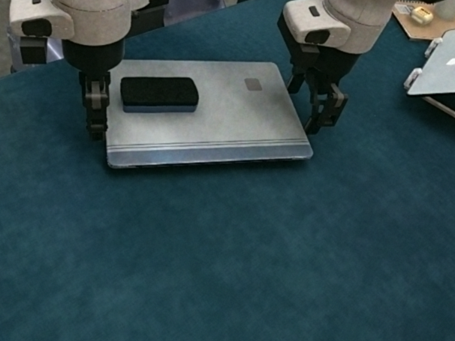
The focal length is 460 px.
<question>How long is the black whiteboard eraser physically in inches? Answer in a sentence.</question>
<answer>The estimate for the length of the black whiteboard eraser is 4.5 inches.</answer>
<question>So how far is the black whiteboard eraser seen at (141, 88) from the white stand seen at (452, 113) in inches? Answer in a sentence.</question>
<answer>The real-world distance between the black whiteboard eraser seen at (141, 88) and the white stand seen at (452, 113) is approximately 23.3 inches.</answer>
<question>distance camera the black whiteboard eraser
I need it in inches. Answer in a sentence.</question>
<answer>The black whiteboard eraser sits 26.2 inches from the camera.</answer>
